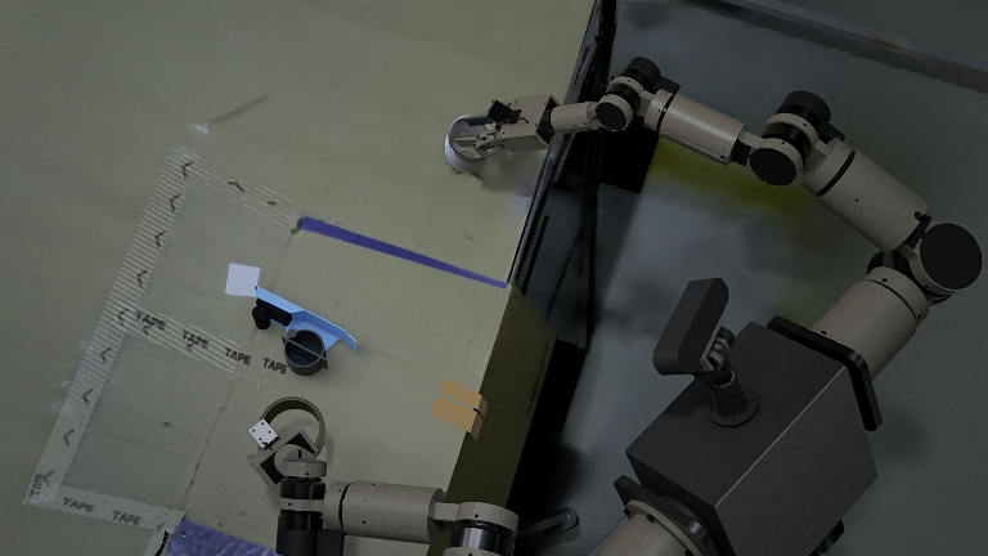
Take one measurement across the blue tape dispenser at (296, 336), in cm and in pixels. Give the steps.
Physical size: about 9.0 cm
Endpoints: (285, 360), (309, 311)
Apparent size = sqrt((309 - 285)^2 + (360 - 311)^2) = 55 px
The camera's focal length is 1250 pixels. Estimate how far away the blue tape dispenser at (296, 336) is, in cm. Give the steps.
Distance = focal length * physical size / apparent size = 1250 * 9.0 / 55 = 204.5 cm
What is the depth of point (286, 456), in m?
1.62
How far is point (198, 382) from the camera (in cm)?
205.0
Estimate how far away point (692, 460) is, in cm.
173.0
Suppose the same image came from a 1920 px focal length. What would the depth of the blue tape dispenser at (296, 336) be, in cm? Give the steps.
Distance = focal length * physical size / apparent size = 1920 * 9.0 / 55 = 314.2 cm
